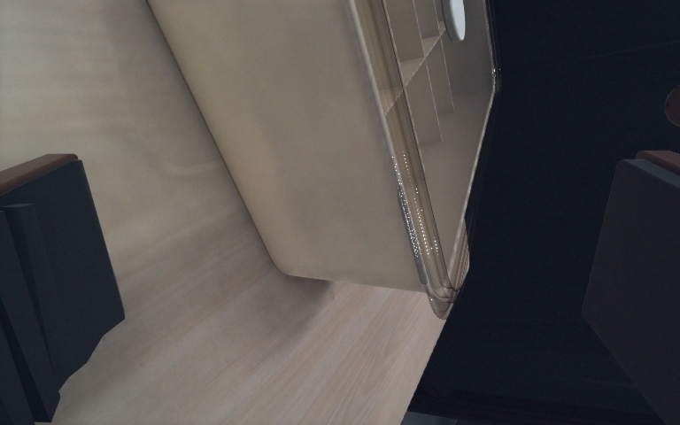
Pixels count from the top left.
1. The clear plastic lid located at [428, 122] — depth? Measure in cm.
I'd estimate 18.8 cm.
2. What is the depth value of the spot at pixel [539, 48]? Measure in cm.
Looks like 128.4 cm.
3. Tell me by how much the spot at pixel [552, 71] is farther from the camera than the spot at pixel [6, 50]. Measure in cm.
Something like 121.4 cm.
